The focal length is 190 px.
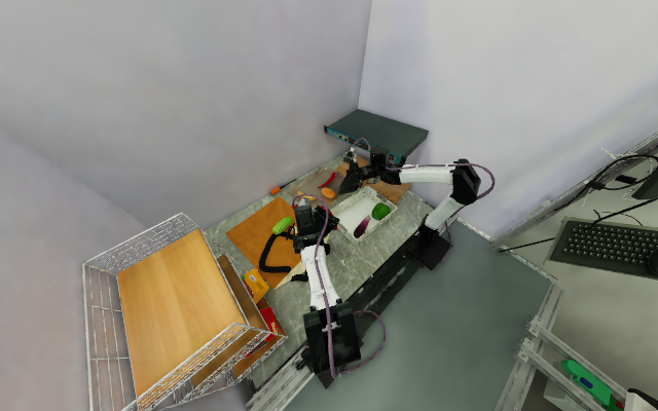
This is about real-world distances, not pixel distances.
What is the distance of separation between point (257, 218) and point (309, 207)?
1.779 ft

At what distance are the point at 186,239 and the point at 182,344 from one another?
23.5 cm

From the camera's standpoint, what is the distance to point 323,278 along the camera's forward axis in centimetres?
42.5

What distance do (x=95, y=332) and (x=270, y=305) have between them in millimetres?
512

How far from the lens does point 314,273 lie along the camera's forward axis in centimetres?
43.9

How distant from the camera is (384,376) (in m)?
0.652

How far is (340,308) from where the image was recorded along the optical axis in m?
0.362

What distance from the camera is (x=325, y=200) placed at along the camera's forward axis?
1117mm

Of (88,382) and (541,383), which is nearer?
(88,382)

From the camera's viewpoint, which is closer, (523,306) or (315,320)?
(315,320)

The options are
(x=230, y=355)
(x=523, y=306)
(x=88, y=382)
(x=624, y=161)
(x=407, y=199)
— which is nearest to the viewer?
(x=88, y=382)

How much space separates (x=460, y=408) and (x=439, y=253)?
0.522 metres

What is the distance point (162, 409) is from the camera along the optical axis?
353 mm

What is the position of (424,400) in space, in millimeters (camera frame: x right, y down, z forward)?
(304, 624, 621)

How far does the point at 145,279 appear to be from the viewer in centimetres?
43.7

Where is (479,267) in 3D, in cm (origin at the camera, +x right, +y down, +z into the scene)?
(69.0, 28.5, 89.0)

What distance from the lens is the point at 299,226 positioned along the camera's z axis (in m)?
0.598
